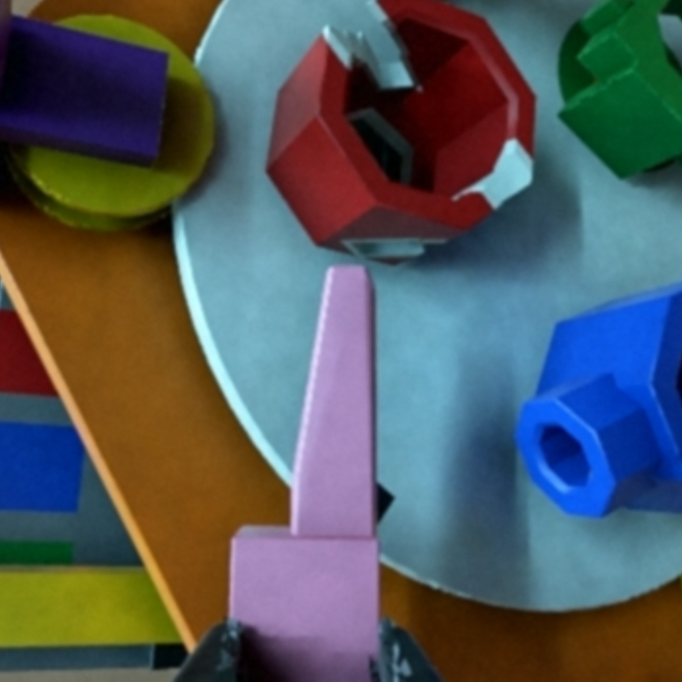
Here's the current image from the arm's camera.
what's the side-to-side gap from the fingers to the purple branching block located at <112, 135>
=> 1.2in left
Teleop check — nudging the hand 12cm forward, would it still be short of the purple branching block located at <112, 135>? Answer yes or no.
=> no
